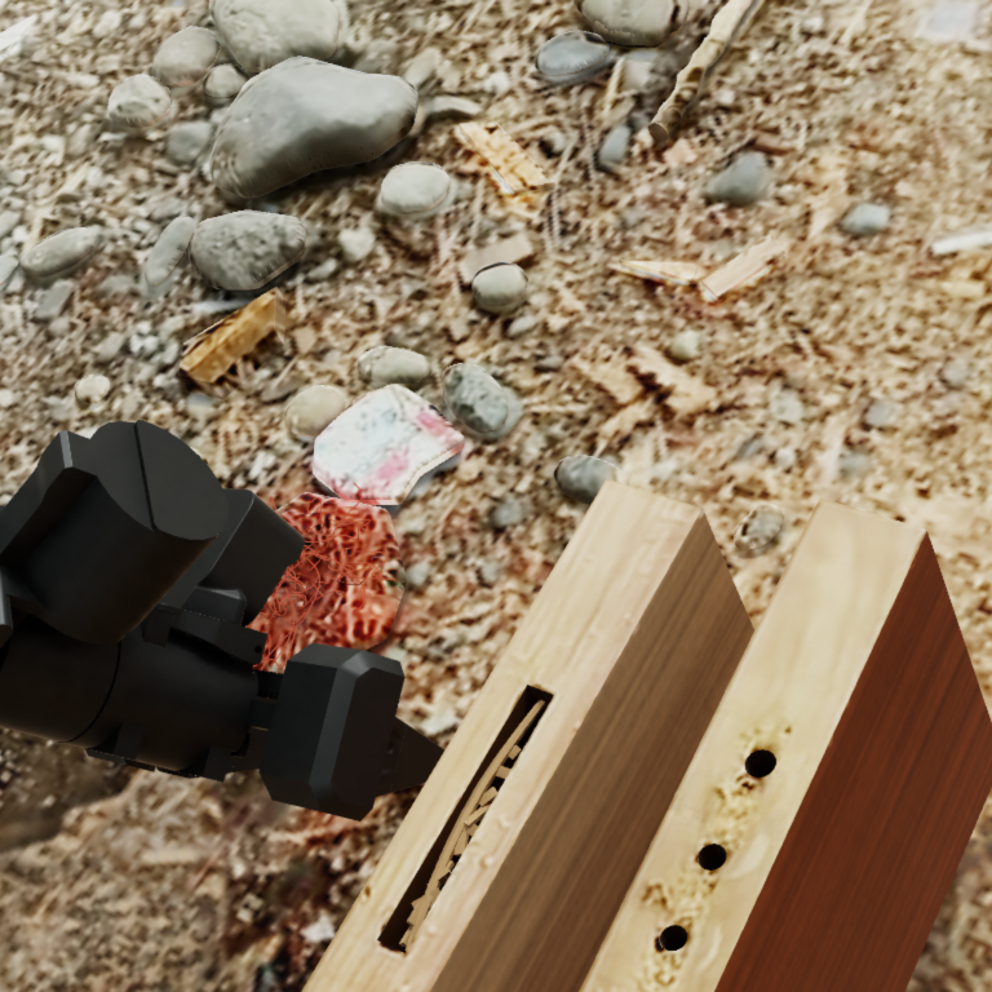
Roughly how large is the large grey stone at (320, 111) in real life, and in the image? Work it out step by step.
Actual span ~ 12.3 cm
Edges: (210, 148), (410, 82)
Span in pixels = sqrt((410 - 210)**2 + (148 - 82)**2) = 211 px
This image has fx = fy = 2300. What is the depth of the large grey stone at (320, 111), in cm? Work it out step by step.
Distance from the camera = focal length * actual span / span in pixels = 2300 * 12.3 / 211 = 134.1 cm
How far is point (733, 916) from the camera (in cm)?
73.4
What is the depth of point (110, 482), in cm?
80.0
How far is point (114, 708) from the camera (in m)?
0.86
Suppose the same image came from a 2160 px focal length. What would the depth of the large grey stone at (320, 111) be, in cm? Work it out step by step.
Distance from the camera = focal length * actual span / span in pixels = 2160 * 12.3 / 211 = 125.9 cm
